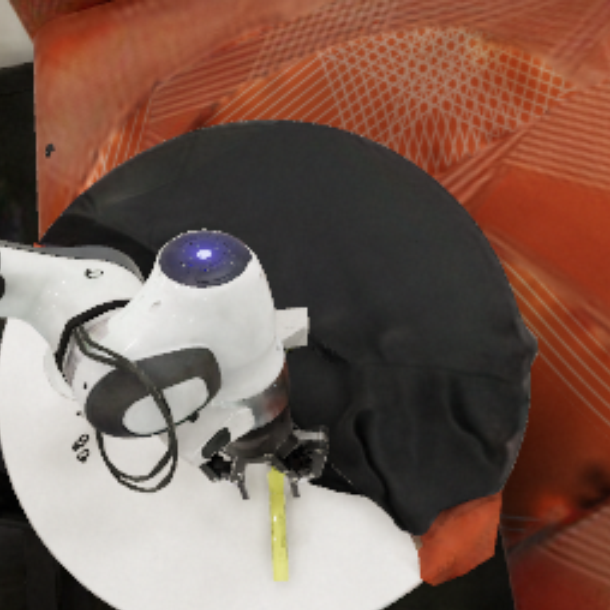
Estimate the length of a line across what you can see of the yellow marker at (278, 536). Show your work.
Real size ~ 8.9 cm
Endpoints: (276, 494), (281, 580)
Size in the image = sqrt((281 - 276)**2 + (580 - 494)**2) = 86 px
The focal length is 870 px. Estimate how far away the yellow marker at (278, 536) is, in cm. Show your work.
Depth = focal length * real size / size in the image = 870 * 8.9 / 86 = 90.0 cm
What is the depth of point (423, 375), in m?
0.899
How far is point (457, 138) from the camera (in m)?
1.259
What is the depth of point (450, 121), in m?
1.268
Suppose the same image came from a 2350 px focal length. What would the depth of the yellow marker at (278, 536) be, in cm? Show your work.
Depth = focal length * real size / size in the image = 2350 * 8.9 / 86 = 243.2 cm
